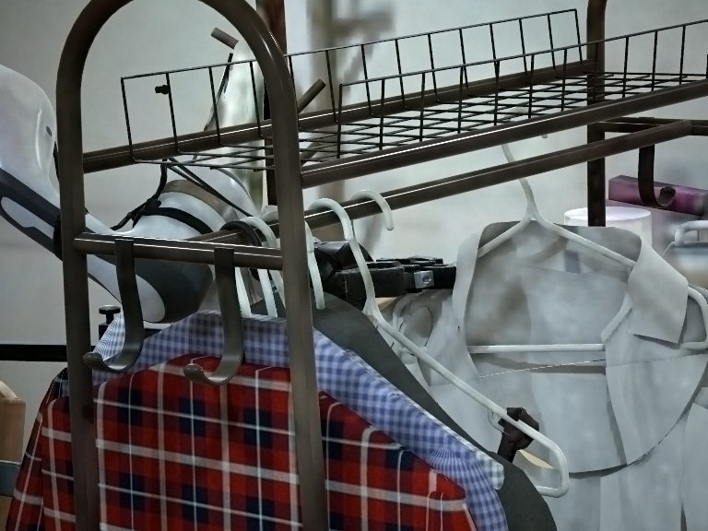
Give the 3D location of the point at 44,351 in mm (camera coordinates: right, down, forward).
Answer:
(-398, 111, 3007)

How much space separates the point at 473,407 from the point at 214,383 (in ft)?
1.99

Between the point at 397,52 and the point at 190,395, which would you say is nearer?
the point at 190,395

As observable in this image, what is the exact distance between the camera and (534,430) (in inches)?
73.31

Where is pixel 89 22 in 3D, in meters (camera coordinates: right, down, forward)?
(-0.199, -0.183, 1.758)

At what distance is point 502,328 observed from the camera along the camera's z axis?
2.29 m

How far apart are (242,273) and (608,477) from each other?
0.45 m

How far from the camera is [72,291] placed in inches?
71.47

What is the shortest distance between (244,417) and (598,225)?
2.609 feet

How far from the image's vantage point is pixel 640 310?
84.56 inches

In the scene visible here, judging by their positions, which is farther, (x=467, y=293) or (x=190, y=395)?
(x=467, y=293)

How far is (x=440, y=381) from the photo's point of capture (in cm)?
229.0

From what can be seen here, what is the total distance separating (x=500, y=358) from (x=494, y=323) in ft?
0.12

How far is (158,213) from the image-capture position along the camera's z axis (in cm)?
233.5

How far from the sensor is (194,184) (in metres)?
2.36

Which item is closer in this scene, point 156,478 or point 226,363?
point 226,363

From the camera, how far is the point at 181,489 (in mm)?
1853
